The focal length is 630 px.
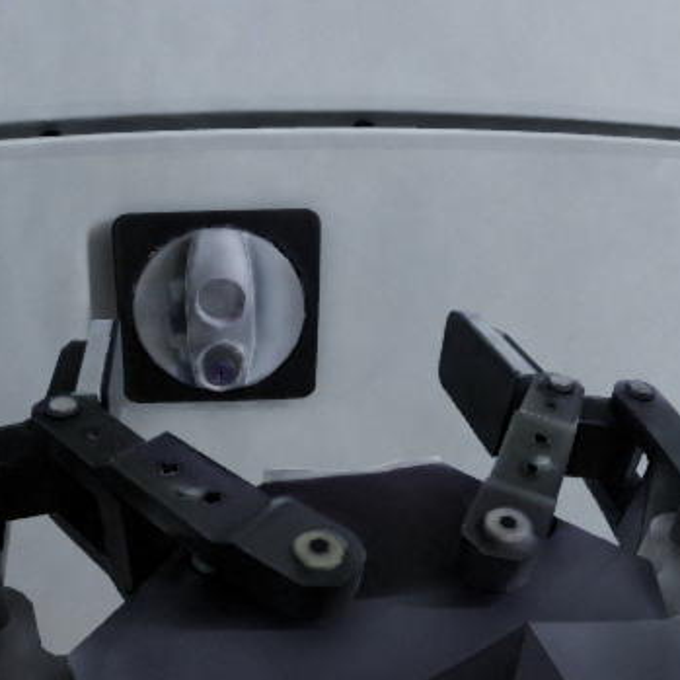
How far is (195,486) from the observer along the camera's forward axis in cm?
8.6

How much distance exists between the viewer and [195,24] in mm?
241

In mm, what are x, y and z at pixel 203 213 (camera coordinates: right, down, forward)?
(-54, -51, 245)

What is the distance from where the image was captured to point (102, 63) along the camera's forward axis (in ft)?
0.780

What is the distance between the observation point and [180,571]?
80 mm

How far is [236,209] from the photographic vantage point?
0.252 m

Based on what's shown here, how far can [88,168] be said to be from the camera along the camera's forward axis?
0.231 metres

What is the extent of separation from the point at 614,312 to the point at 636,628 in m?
0.292

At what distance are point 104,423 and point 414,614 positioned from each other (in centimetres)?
6.0

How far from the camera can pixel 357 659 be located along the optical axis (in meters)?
0.071

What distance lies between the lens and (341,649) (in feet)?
0.235

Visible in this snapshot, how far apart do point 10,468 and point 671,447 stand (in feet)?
0.398

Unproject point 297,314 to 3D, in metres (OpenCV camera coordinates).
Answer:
(-0.018, -0.011, 0.271)

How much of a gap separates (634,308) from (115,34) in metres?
0.291

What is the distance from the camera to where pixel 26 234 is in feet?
0.772

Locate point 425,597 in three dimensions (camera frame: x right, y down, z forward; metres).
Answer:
(0.013, 0.034, 0.079)
